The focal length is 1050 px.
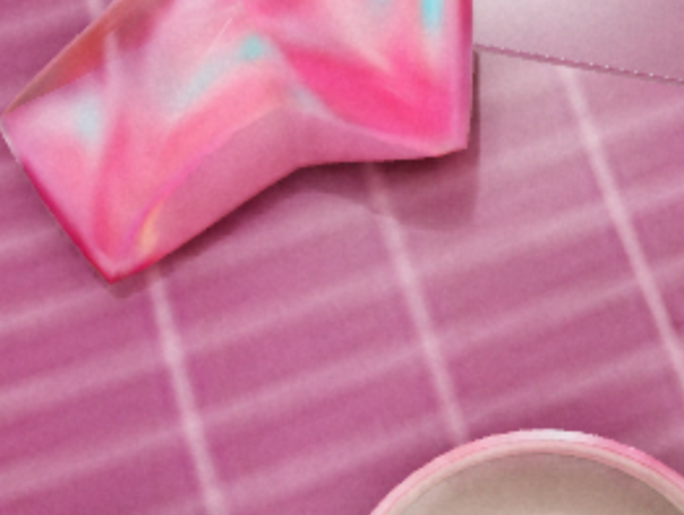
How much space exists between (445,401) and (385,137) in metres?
0.036

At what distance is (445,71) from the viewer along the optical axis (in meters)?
0.138

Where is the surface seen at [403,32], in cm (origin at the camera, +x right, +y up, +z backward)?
(0.8, 3.0, -13.9)

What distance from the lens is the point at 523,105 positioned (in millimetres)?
150

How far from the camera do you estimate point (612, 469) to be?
12.8 cm

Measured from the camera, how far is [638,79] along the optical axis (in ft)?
0.487

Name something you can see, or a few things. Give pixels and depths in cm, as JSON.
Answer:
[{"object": "crumpled pink material", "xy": [335, 6], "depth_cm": 14.0}, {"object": "clear ruler", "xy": [682, 35], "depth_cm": 14.3}]

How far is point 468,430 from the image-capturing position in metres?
0.137

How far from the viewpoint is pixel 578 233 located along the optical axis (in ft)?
0.469

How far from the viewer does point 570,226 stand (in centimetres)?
14.4

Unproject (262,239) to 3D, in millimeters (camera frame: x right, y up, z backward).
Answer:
(-11, 3, -149)

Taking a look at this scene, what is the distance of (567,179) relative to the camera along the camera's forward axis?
146 millimetres

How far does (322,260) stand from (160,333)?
0.024 m
